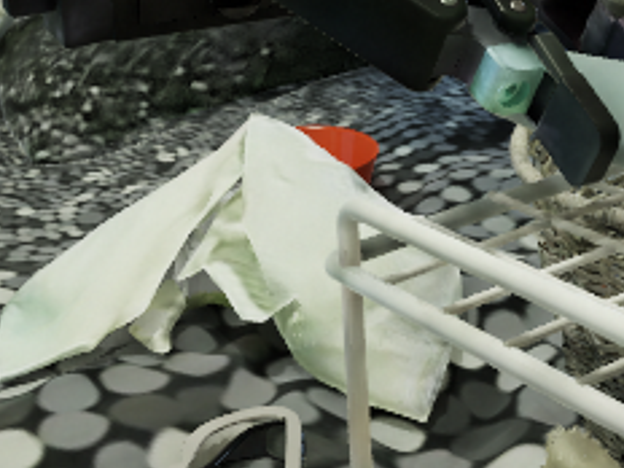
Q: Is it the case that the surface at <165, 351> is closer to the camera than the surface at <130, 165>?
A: yes
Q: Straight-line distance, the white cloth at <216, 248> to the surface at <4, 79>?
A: around 60 centimeters
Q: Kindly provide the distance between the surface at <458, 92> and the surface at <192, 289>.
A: around 53 centimeters
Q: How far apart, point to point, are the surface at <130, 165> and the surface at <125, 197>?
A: around 9 centimeters
